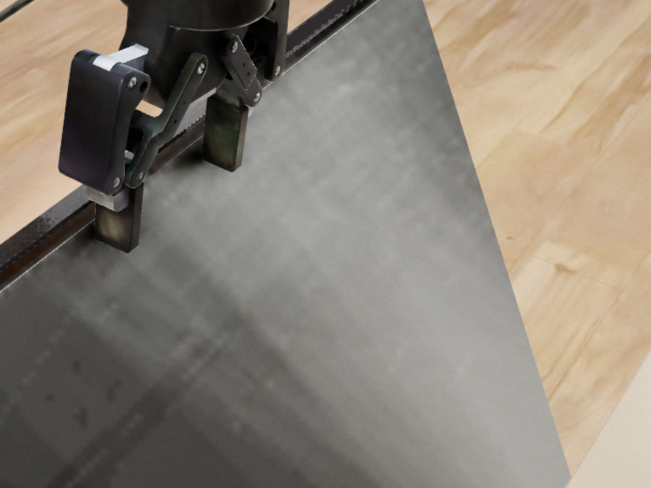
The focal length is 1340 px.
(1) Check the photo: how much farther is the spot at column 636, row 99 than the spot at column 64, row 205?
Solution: 169.7 cm
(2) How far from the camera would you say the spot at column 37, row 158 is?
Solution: 207.8 cm
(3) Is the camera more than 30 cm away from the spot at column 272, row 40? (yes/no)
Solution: Yes
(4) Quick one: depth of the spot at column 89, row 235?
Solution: 64.4 cm
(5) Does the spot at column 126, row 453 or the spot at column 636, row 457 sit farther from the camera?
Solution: The spot at column 126, row 453
